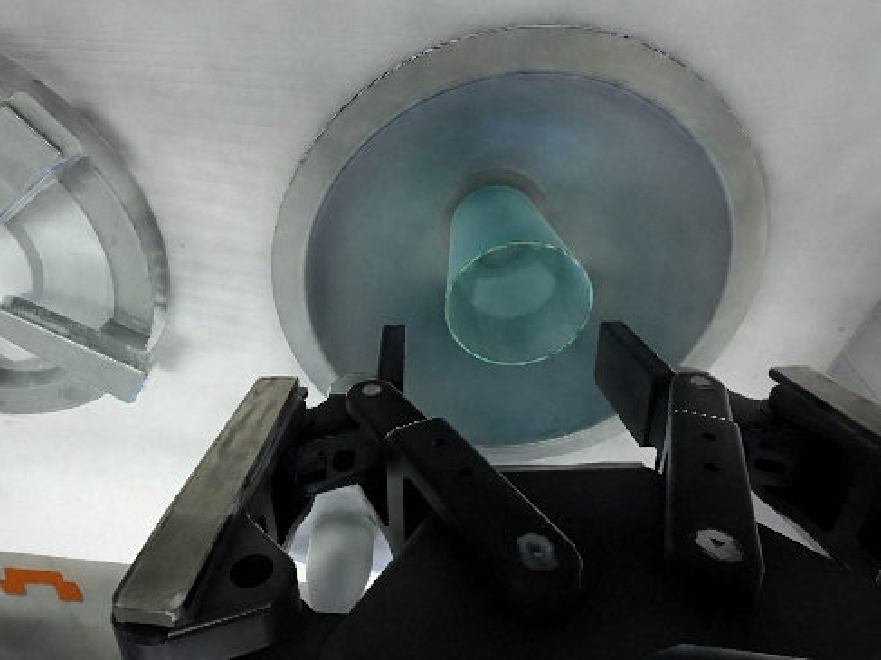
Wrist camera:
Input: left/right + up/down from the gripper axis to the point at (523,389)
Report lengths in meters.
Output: right 0.022, down 0.047
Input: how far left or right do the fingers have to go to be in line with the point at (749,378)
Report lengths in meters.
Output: right 0.103
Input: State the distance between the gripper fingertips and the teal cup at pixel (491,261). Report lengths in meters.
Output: 0.076
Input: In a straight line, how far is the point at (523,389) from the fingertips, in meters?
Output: 0.071
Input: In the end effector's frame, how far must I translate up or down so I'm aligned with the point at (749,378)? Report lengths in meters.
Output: down 0.026
